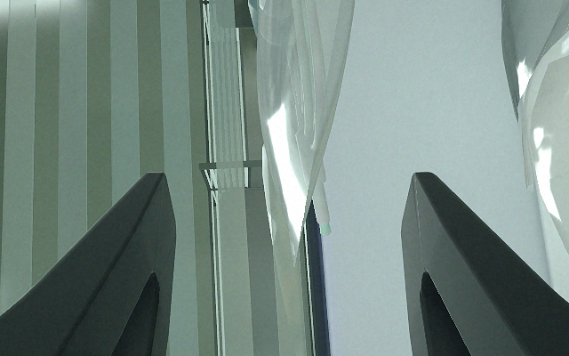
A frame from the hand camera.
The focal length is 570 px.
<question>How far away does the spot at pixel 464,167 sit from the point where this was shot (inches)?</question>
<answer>13 in</answer>
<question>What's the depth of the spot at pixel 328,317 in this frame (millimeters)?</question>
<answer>309 mm</answer>
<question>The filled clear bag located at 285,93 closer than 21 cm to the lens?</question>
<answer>yes</answer>
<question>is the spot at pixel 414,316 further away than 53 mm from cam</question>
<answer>yes</answer>
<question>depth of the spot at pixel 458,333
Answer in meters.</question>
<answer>0.08 m</answer>
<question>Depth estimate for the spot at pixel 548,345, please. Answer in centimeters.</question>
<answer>5 cm</answer>
